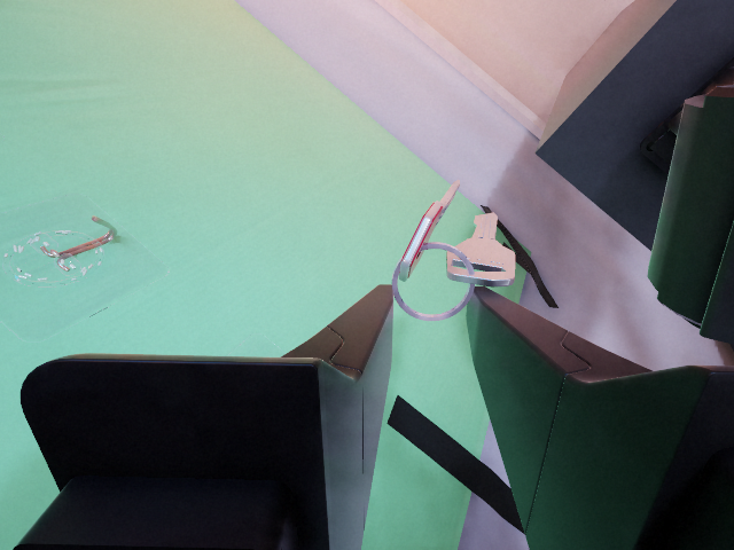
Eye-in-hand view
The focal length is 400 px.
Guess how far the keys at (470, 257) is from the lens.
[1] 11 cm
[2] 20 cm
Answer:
[1] 11 cm
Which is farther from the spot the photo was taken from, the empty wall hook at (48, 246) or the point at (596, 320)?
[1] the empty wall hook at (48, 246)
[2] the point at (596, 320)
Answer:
[2] the point at (596, 320)
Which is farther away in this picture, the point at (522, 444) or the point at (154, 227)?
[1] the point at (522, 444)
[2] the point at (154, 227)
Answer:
[2] the point at (154, 227)
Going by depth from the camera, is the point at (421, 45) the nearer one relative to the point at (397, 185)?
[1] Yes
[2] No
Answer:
[2] No
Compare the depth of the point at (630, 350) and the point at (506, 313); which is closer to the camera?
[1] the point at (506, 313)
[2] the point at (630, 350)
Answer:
[1] the point at (506, 313)
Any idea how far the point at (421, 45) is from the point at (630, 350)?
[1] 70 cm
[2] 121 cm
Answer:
[1] 70 cm
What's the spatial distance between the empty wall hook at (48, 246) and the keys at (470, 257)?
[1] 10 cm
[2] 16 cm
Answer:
[2] 16 cm
